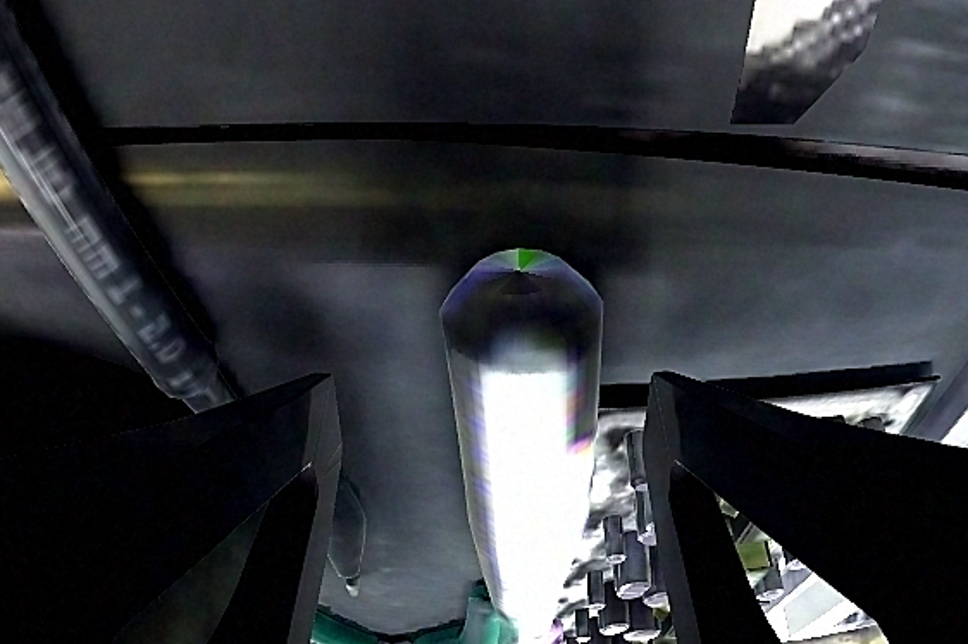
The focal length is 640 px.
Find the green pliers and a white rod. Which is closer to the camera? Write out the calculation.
Green pliers: pixel (484, 634), depth ≈ 16.6 cm
White rod: pixel (517, 515), depth ≈ 10.2 cm
Depths: 10.2 < 16.6
Closer to the camera: white rod
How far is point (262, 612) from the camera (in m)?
0.063
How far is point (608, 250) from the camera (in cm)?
8.5
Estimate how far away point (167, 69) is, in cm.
6.9
